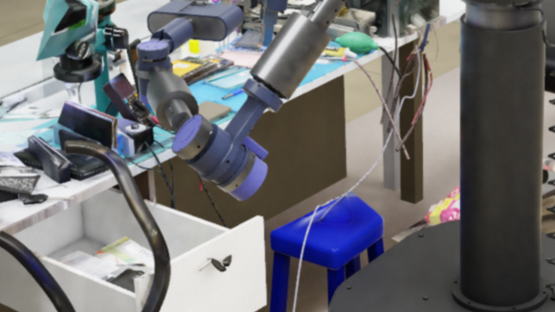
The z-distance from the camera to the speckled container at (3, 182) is 300 cm.
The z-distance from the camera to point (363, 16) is 373 cm.
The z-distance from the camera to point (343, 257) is 338 cm.
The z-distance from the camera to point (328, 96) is 465 cm.
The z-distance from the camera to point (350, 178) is 480 cm.
